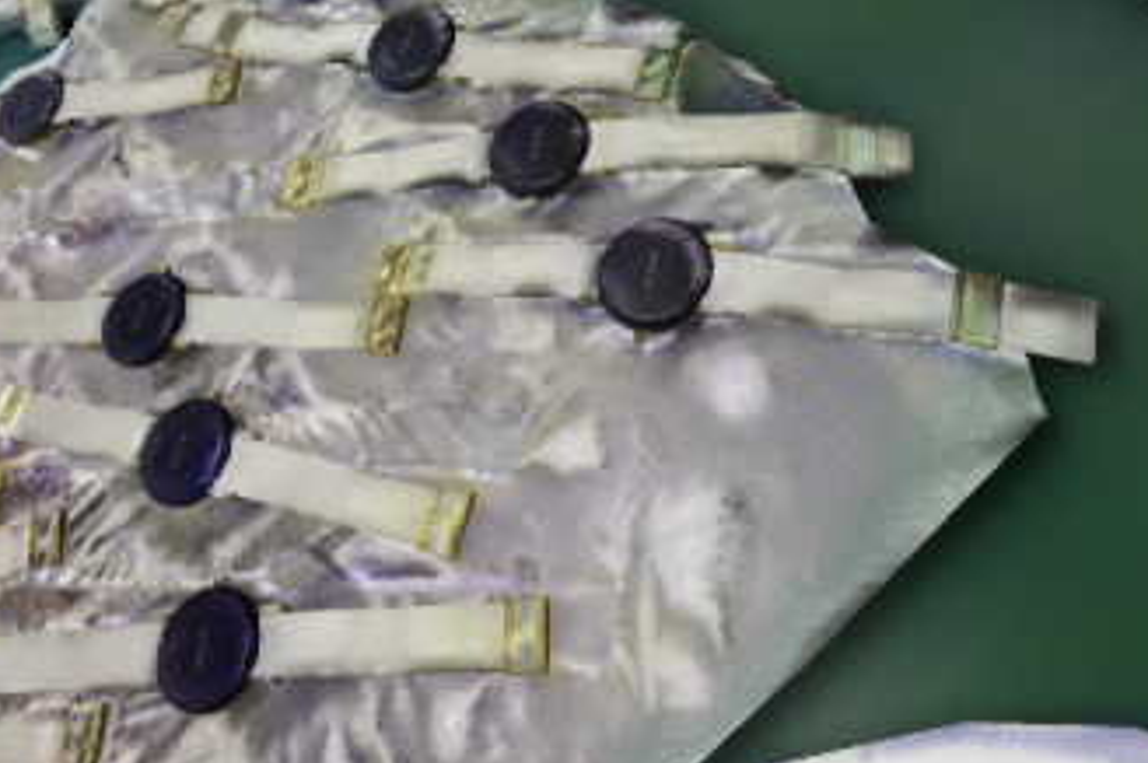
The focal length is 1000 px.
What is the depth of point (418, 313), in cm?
31.8
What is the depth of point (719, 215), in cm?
29.8
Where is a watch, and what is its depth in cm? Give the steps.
Location: (642, 281)
Endpoints: (378, 266), (1095, 300)
Span in the image = sqrt((1095 - 378)^2 + (300 - 266)^2) = 718 px
Real span: about 21.2 cm
Distance = focal length * real span / span in the image = 1000 * 21.2 / 718 = 29.5 cm
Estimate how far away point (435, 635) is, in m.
0.271
